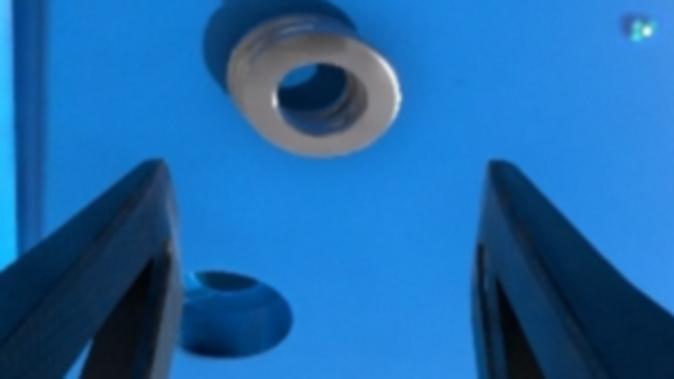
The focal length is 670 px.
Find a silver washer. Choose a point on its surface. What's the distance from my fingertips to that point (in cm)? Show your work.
Where the fingertips would meet: at (322, 195), depth ≈ 10.4 cm
Silver washer: at (357, 50), depth ≈ 12.0 cm
Forward = object depth − fingertip depth = 12.0 − 10.4 = 1.6 cm
Right of the fingertips ≈ 0.5 cm
Down from the fingertips ≈ -2.3 cm
Straight-line distance = √(forward² + right² + down²) = √(1.6² + 0.5² + (-2.3)²) = 2.8 cm
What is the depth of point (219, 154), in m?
0.148
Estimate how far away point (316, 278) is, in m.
0.175
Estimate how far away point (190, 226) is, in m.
0.162
